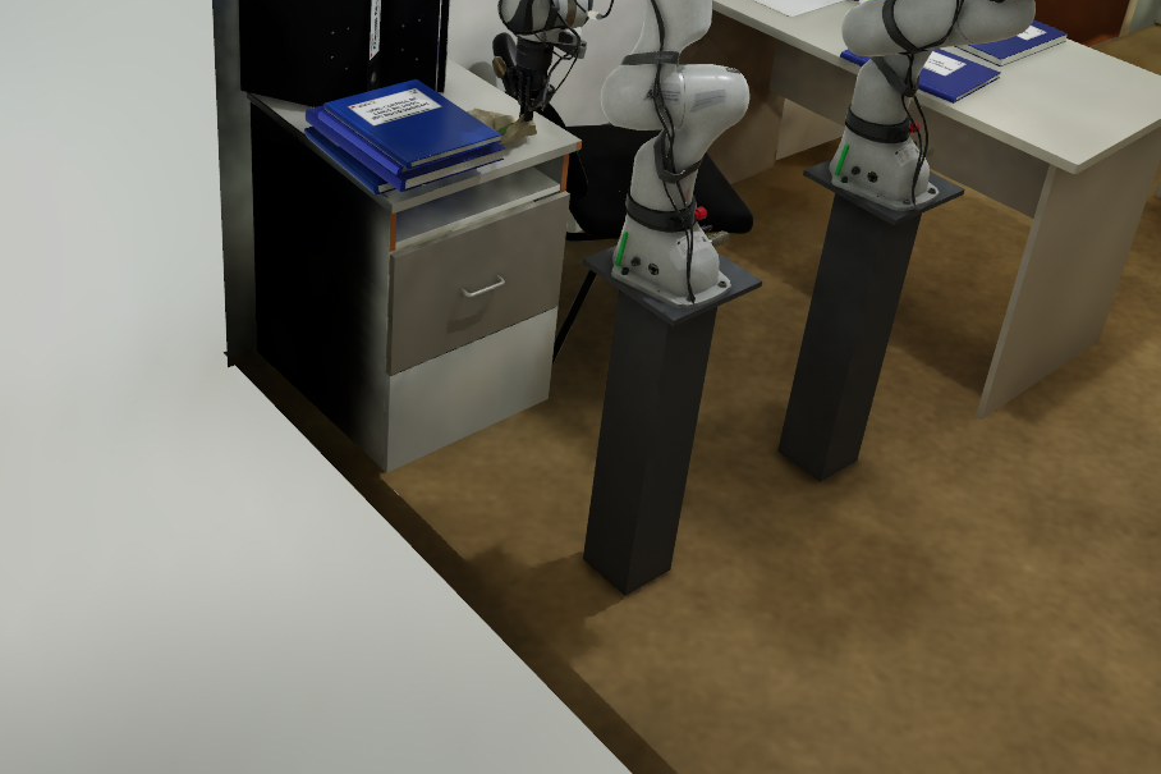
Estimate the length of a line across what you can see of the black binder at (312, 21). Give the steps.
True size ≈ 30.9 cm
Edges: (239, 19), (382, 24)
Size in pixels = sqrt((382 - 239)^2 + (24 - 19)^2) = 143 px
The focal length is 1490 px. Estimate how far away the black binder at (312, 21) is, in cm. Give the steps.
Distance = focal length * true size / size in pixels = 1490 * 30.9 / 143 = 322.0 cm
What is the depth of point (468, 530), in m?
3.181
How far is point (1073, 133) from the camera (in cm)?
330.5
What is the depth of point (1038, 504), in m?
3.379
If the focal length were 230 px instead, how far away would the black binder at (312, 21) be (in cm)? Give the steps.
Distance = focal length * true size / size in pixels = 230 * 30.9 / 143 = 49.7 cm
